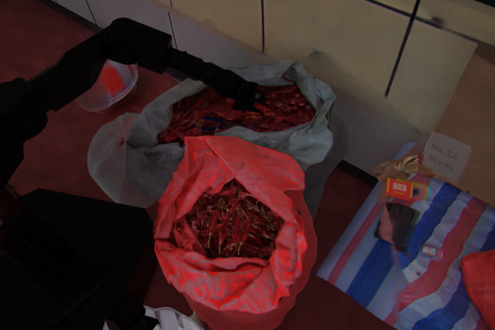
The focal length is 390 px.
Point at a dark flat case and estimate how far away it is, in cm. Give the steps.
Pixel: (402, 219)
Endpoints: (379, 218), (409, 229)
Size in the image = √((409 − 379)² + (229 − 218)²) = 32 px
Actual size ≈ 10.1 cm
Distance = focal length × actual size ÷ size in the image = 390 × 10.1 ÷ 32 = 123.1 cm
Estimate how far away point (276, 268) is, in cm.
105.7
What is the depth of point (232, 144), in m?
1.17
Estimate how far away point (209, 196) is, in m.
1.25
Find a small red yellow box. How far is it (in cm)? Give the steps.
Pixel: (401, 186)
Endpoints: (385, 186), (412, 192)
Size in the image = √((412 − 385)² + (192 − 186)²) = 28 px
Actual size ≈ 9.2 cm
Distance = focal length × actual size ÷ size in the image = 390 × 9.2 ÷ 28 = 128.1 cm
